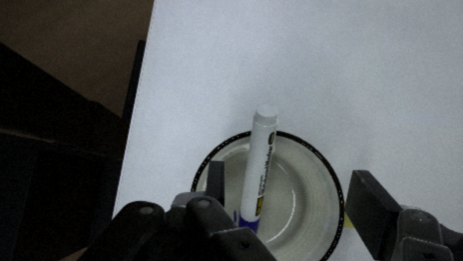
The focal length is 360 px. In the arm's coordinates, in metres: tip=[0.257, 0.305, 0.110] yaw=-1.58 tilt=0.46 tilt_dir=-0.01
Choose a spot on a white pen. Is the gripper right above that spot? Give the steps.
White pen: pixel (262, 160)
Where the gripper would land: (265, 180)
Error right in the image ≈ -0.004 m
Error up in the image ≈ 0.012 m
Image right, in the arm's axes = (cos(yaw), sin(yaw)) = (cos(-1.58), sin(-1.58)) = (-0.009, -1.000)
Image up, in the arm's axes = (-sin(yaw), cos(yaw)) = (1.000, -0.009)
Move = error right * image right + error up * image up = -0.004 * (-0.009, -1.000) + 0.012 * (1.000, -0.009) = (0.012, 0.004) m
New position = tip + move = (0.257, 0.305) + (0.012, 0.004) = (0.269, 0.309) m
Distance to move = sqrt(0.012^2 + 0.004^2) = 0.013 m
Lined up (within 0.02 m)? 0.013 < 0.02, so yes
